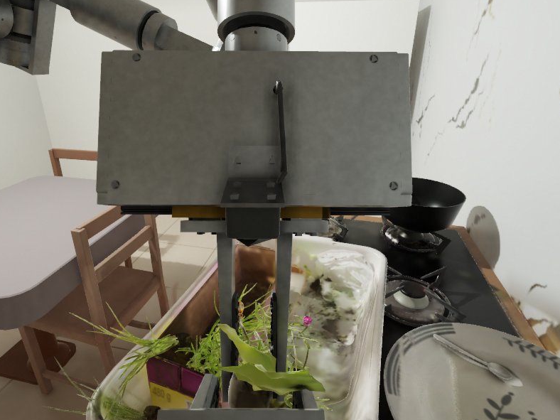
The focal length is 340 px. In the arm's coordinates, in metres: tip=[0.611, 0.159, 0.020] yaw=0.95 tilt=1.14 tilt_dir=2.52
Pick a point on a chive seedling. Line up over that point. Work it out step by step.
Chive seedling: pixel (175, 340)
Spot straight below the gripper: (255, 407)
Gap right in the image ≈ -0.100 m
Gap up in the image ≈ 0.197 m
Image right, in the arm's axes = (cos(yaw), sin(yaw)) = (cos(0.95), sin(0.95)) = (0.582, 0.813)
Image up, in the arm's axes = (-sin(yaw), cos(yaw)) = (-0.813, 0.582)
Move = gap right · image right + gap up · image up = -0.100 · (0.582, 0.813) + 0.197 · (-0.813, 0.582) = (-0.218, 0.033) m
Goal = tip + move = (0.611, 0.159) + (-0.218, 0.033) = (0.393, 0.192) m
Distance to move = √((-0.218)² + 0.033²) = 0.220 m
Lined up before the move (within 0.02 m)? 0.220 ≥ 0.02, so no
